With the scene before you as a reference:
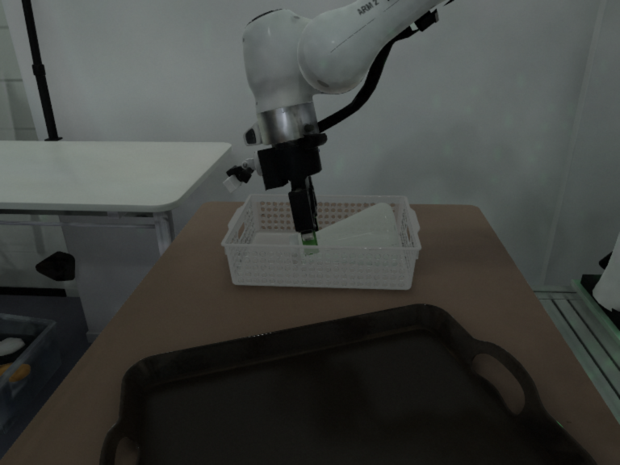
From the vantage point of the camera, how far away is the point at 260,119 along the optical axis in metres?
0.689

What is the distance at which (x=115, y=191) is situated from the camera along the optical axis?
1116mm

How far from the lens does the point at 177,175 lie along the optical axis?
1.221m

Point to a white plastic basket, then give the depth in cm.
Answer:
(258,266), 69.8 cm

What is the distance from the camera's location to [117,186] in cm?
114.8

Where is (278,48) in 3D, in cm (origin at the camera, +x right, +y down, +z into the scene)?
(-4.4, -25.2, 64.5)

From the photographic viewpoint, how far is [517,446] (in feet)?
1.451

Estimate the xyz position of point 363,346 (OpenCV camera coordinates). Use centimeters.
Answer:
(6.6, 14.0, 57.8)

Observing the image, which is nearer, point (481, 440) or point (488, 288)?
point (481, 440)

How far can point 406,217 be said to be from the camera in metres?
0.794

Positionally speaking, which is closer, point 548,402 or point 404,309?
point 548,402

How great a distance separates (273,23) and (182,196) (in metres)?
0.543

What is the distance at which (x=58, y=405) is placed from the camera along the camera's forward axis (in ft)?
1.660

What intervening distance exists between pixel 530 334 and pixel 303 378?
0.301 metres

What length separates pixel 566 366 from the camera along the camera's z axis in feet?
1.796

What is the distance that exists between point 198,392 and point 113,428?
10.1cm

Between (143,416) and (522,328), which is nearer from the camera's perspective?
(143,416)
